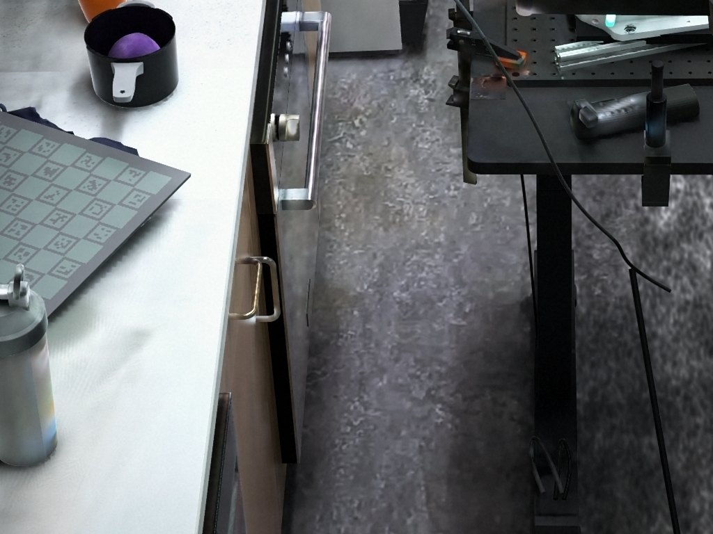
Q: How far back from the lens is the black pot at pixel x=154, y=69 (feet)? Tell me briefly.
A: Estimated at 10.6ft.
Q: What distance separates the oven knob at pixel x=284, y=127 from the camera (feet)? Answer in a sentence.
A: That's 11.6ft.
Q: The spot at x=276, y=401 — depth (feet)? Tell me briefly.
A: 12.2ft, roughly.
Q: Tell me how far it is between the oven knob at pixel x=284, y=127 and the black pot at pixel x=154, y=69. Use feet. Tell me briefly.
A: approx 1.1ft
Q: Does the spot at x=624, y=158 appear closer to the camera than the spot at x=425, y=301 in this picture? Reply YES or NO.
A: YES
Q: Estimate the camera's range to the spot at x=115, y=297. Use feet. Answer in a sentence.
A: The depth is 9.8ft.
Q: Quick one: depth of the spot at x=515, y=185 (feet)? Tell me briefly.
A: 14.8ft or so.
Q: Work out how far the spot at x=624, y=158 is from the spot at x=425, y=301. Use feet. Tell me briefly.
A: Roughly 3.3ft.
